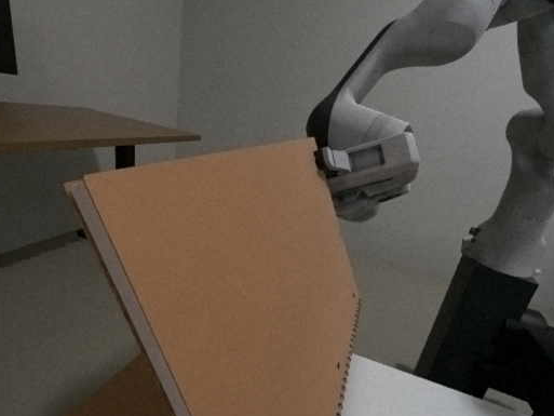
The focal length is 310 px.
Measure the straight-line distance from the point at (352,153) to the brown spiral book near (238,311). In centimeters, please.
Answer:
That's roughly 26 centimetres.
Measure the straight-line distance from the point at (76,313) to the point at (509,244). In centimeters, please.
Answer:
That's roughly 154 centimetres.
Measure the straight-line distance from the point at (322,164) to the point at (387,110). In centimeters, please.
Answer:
That's roughly 198 centimetres.
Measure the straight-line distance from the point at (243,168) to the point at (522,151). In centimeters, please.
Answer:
That's roughly 80 centimetres.
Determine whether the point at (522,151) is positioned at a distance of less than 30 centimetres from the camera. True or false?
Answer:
False
